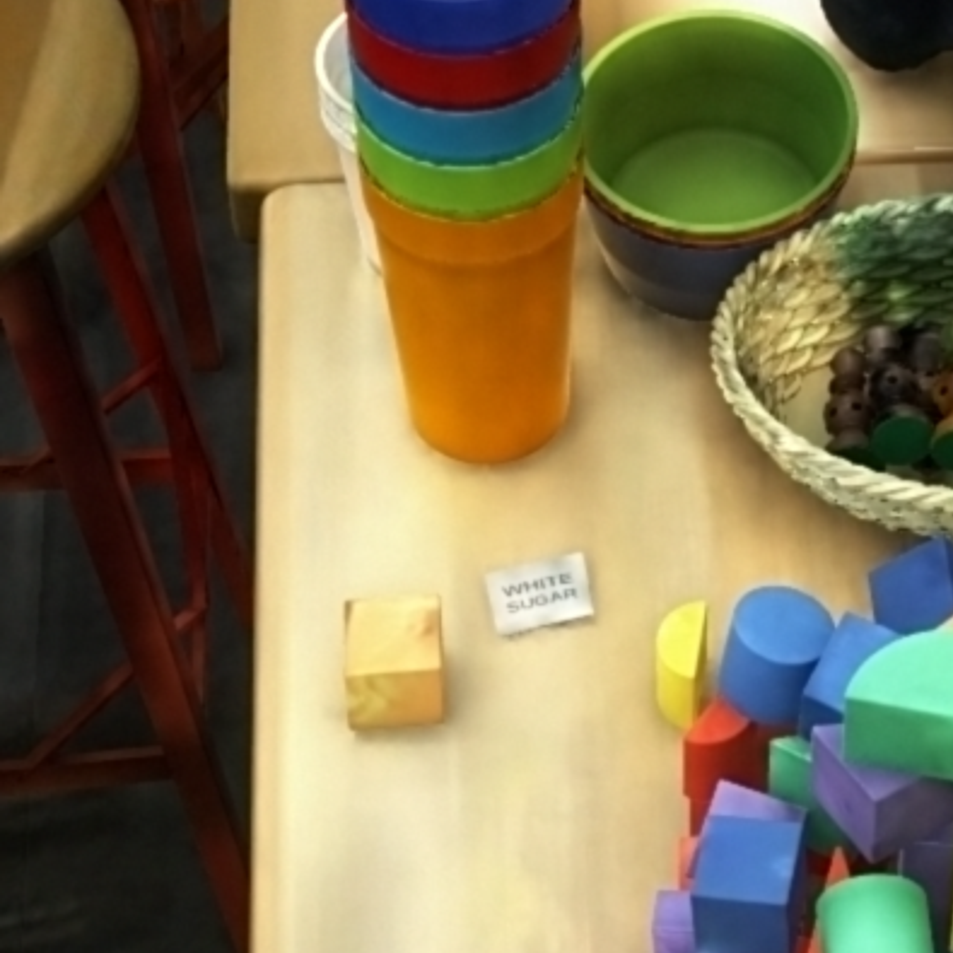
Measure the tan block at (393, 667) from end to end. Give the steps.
Actual size: about 5.0 cm
Edge pixels: (389, 596), (397, 726)
Size in the image = sqrt((397 - 389)^2 + (726 - 596)^2) = 130 px
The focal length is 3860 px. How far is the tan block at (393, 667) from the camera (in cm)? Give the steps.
Depth = focal length * actual size / size in the image = 3860 * 5.0 / 130 = 148.5 cm
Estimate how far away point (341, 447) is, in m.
1.59
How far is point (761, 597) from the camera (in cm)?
140.9
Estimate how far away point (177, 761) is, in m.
2.44
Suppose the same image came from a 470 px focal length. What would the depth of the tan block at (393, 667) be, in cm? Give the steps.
Depth = focal length * actual size / size in the image = 470 * 5.0 / 130 = 18.1 cm
